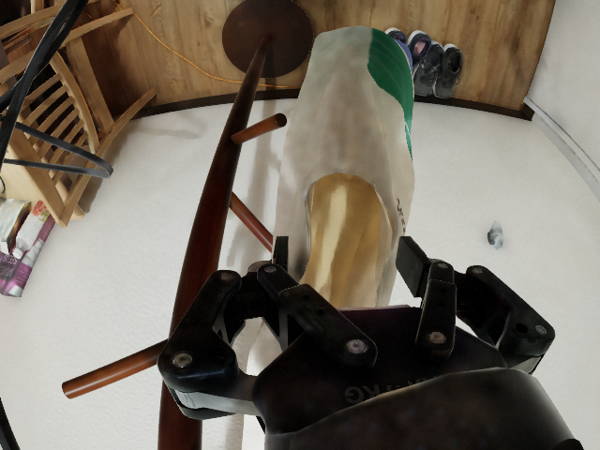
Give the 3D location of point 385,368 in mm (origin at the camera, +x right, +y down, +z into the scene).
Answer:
(24, 41, 67)

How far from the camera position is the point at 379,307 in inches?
3.78

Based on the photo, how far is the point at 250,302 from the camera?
111 millimetres

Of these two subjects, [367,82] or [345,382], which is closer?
[345,382]

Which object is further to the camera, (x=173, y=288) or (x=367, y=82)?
(x=173, y=288)

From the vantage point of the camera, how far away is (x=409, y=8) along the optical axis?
84.7 cm

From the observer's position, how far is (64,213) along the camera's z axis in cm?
57.0

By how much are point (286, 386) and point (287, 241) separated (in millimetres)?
93

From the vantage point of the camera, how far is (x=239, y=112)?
463mm

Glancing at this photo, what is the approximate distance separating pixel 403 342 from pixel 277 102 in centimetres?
117.9

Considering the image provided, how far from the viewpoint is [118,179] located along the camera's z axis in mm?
820

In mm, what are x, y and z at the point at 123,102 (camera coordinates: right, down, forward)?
(-945, -654, 1137)

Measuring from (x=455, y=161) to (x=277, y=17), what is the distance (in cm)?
89.7

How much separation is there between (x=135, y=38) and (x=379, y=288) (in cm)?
142.0

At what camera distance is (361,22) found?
0.919 meters

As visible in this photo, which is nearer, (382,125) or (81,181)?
(382,125)

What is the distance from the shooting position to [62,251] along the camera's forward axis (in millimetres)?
622

